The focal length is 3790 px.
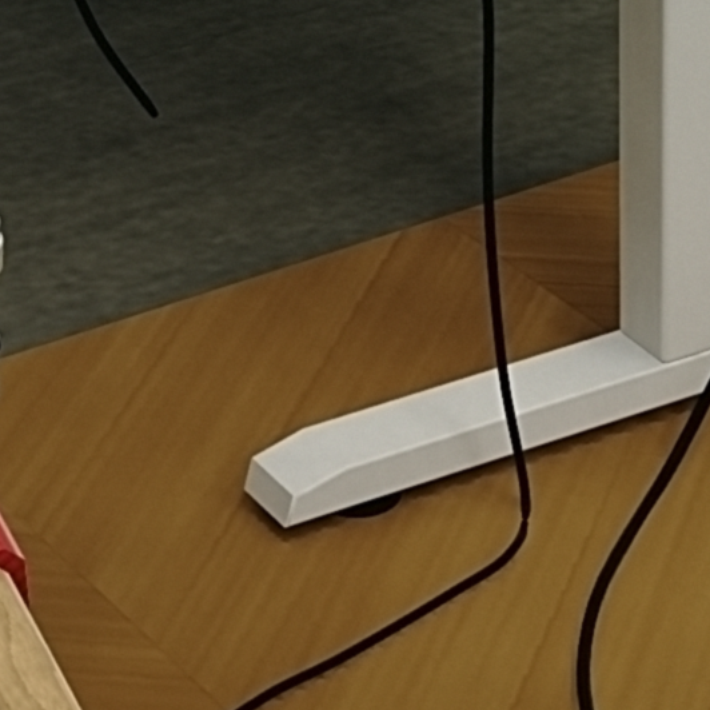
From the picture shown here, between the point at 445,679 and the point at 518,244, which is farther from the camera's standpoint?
the point at 518,244

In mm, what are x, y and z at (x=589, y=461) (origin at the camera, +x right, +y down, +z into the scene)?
(129, 59, 2090)

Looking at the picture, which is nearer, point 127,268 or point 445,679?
point 445,679

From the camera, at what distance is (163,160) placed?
244.1 cm

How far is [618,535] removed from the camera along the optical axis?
6.632 ft

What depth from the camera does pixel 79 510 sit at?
6.777 ft

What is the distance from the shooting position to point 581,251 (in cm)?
230.6

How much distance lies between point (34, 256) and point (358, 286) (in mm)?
207

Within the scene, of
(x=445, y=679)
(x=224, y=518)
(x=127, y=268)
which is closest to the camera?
(x=445, y=679)

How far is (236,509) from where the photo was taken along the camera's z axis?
2060 mm

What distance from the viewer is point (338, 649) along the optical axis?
6.355ft

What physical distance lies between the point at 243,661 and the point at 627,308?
338 millimetres

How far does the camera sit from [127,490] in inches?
81.97

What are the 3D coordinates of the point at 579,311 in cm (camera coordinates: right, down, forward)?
(13.3, -2.6, 224.0)

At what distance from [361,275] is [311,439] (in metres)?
0.261

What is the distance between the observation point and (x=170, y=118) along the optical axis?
2.495 m

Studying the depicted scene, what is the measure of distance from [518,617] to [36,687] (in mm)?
1180

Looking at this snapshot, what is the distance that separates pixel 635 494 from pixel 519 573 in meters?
0.100

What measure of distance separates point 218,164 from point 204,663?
0.575 meters

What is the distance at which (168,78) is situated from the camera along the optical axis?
8.363ft

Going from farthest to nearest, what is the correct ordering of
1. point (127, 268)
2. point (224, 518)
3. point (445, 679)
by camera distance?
point (127, 268) > point (224, 518) > point (445, 679)

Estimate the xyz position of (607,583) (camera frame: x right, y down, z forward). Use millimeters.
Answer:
(132, 119, 1970)
